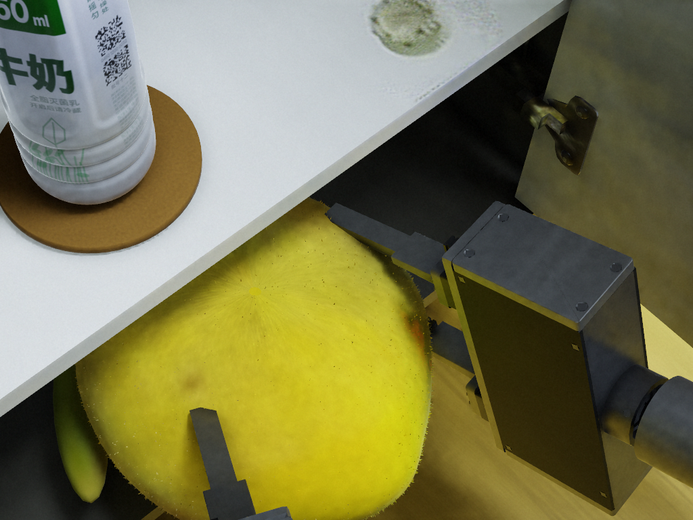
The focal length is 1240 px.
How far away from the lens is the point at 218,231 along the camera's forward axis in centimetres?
56.0

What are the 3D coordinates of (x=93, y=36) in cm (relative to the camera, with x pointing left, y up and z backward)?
(9.5, 8.4, -46.6)

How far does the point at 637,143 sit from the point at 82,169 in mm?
308

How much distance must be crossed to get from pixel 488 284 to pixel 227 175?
0.131 meters

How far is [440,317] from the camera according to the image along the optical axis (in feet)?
2.941

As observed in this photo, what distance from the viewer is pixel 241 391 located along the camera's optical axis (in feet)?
1.949

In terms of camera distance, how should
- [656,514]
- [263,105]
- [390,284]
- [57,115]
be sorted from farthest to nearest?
[656,514] > [390,284] > [263,105] > [57,115]

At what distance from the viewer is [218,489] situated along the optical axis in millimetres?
553

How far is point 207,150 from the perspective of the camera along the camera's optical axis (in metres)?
0.582

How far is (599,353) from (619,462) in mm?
91

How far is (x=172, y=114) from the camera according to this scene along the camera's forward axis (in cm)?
58.4

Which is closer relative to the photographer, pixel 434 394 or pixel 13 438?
pixel 13 438

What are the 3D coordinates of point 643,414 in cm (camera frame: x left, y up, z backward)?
(-13.5, -7.0, -55.9)

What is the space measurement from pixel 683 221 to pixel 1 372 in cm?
37.5

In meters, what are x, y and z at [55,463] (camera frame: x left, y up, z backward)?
(0.166, -0.116, -0.702)

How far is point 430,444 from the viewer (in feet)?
2.776

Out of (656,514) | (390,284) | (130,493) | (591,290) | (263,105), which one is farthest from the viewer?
(656,514)

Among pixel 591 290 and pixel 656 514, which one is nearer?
pixel 591 290

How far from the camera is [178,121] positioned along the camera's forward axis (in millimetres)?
582

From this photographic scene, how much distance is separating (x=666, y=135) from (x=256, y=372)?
249 millimetres

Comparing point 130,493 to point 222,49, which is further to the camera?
point 130,493

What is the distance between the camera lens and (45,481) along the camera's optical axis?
0.697 meters

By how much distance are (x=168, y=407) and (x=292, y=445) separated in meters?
0.069
